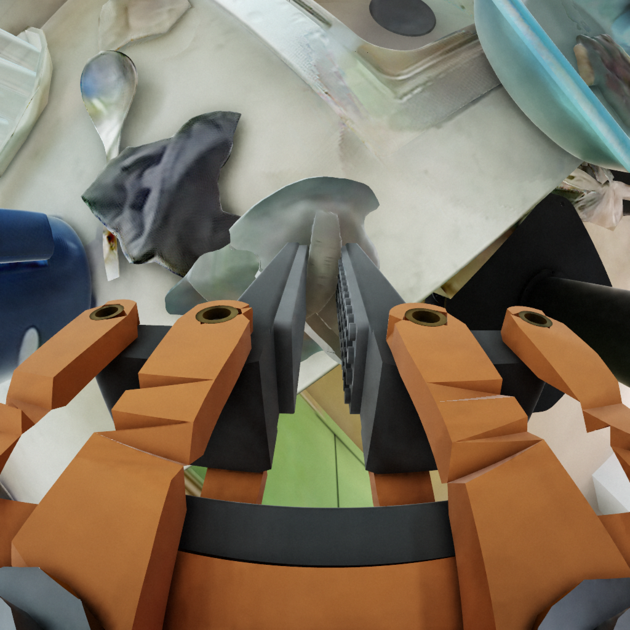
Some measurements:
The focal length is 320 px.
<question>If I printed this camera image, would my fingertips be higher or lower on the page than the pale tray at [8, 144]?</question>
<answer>Lower</answer>
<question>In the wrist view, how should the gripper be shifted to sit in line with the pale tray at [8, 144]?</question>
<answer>Left by 33.6 centimetres and up by 11.9 centimetres</answer>
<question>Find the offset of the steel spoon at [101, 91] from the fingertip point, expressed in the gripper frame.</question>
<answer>Left by 19.9 centimetres, up by 13.7 centimetres and forward by 14.7 centimetres</answer>
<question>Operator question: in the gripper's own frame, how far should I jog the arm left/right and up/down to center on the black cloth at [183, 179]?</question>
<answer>Left by 9.7 centimetres and up by 3.8 centimetres</answer>
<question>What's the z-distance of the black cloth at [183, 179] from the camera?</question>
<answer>19.6 centimetres</answer>
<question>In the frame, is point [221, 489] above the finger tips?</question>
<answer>No</answer>
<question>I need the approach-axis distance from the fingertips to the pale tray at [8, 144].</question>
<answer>14.0 centimetres</answer>
